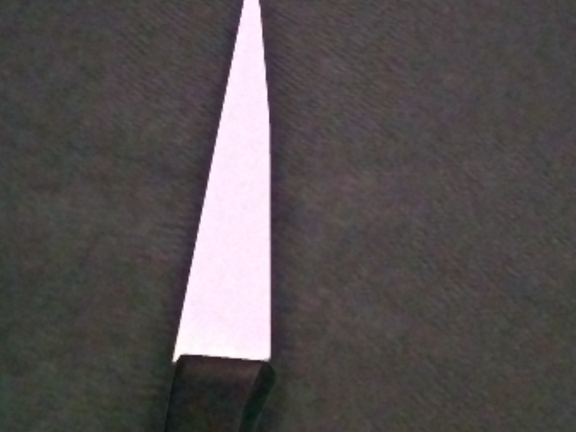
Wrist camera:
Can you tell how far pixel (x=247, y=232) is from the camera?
About 164 mm.

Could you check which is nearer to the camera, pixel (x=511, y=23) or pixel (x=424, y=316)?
Pixel (x=424, y=316) is closer.

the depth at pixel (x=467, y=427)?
Approximately 156 mm.

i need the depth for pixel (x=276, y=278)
It's about 169 mm away.

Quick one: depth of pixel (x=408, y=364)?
Pixel (x=408, y=364) sits about 161 mm away.

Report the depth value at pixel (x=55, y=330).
Somewhere near 164 mm.

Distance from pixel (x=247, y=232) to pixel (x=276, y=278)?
Around 10 mm.

